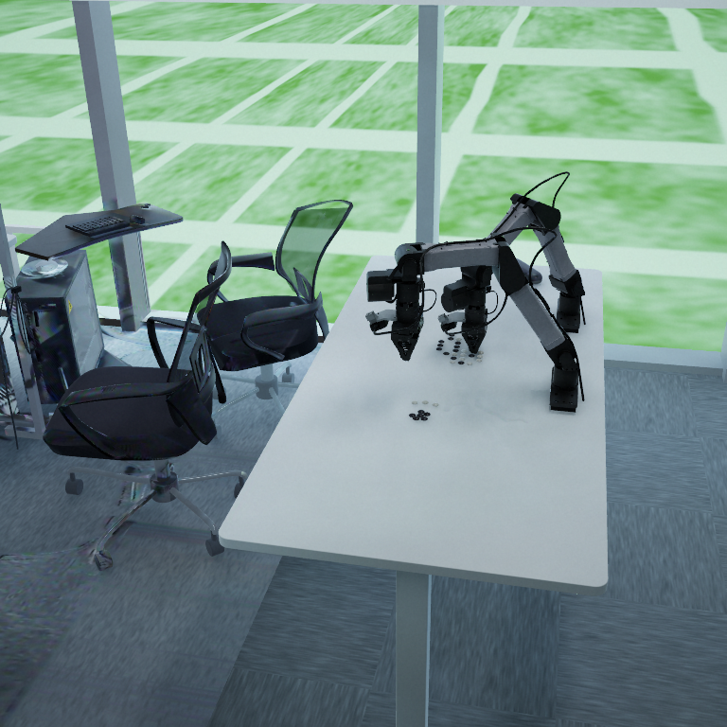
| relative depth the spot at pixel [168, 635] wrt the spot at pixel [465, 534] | 2.7 feet |
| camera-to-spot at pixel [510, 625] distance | 9.2 feet |
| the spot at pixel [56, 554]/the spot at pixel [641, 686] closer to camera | the spot at pixel [641, 686] |
